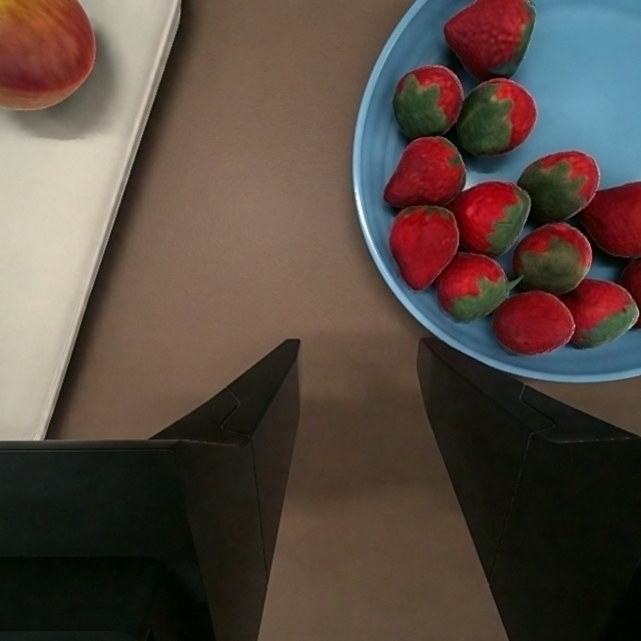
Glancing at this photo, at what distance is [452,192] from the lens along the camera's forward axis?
17.5cm

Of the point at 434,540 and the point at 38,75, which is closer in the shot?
the point at 38,75

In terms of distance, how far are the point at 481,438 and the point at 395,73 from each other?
0.174 meters

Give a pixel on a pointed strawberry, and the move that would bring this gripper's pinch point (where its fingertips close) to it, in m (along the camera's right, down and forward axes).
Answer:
[443, 172], offset (0.042, -0.074, 0.057)

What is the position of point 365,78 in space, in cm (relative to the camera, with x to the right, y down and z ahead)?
(2.3, -12.6, 20.2)

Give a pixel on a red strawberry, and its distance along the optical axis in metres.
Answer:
[541,335], 0.165 metres

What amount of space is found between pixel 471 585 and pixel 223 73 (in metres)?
0.315

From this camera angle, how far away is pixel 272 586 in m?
0.231

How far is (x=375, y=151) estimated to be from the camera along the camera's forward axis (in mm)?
188

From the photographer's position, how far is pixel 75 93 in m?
0.214

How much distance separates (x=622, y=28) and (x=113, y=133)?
10.27 inches

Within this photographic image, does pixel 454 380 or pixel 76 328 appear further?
pixel 76 328

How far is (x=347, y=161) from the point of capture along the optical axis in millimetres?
207

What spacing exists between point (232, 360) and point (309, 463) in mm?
74

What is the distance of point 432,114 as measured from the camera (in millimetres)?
168

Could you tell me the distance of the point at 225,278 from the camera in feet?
0.718

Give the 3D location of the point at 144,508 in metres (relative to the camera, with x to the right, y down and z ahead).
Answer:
(-0.017, 0.019, 0.039)

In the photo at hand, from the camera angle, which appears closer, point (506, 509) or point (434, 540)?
point (506, 509)

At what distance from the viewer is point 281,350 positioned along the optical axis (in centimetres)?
9.8
